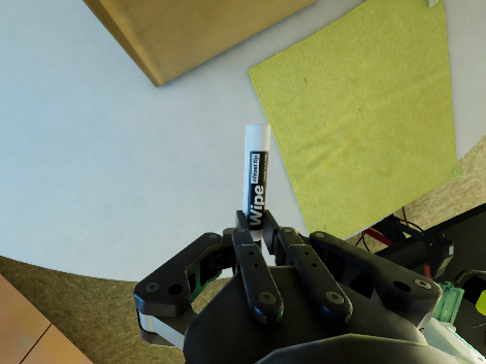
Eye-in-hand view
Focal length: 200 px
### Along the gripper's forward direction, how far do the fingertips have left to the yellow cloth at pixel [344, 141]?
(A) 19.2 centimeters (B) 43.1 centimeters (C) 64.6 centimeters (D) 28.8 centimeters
A

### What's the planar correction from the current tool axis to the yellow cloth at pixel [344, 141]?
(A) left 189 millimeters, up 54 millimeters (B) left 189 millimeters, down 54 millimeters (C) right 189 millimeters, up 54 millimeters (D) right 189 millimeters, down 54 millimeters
C

